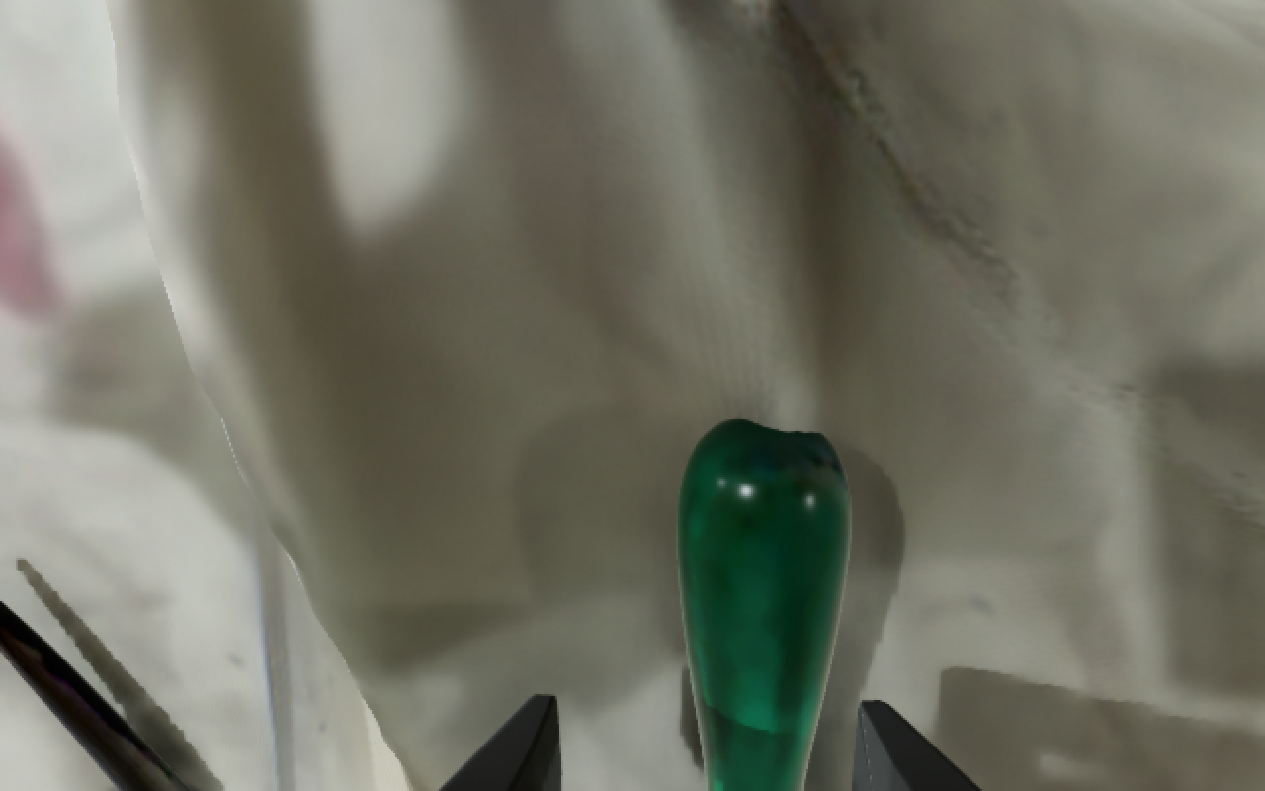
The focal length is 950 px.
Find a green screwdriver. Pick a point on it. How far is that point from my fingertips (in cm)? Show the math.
Where the fingertips would meet: pixel (706, 740), depth: about 11.0 cm
Green screwdriver: pixel (763, 619), depth: about 10.8 cm
Forward = object depth - fingertip depth = 10.8 - 11.0 = -0.2 cm
Right of the fingertips: about 0.6 cm
Down from the fingertips: about -1.5 cm
Distance = sqrt(forward^2 + right^2 + down^2) = sqrt((-0.2)^2 + 0.6^2 + (-1.5)^2) = 1.6 cm
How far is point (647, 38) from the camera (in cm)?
9.9
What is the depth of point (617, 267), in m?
0.114
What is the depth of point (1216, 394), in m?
0.117
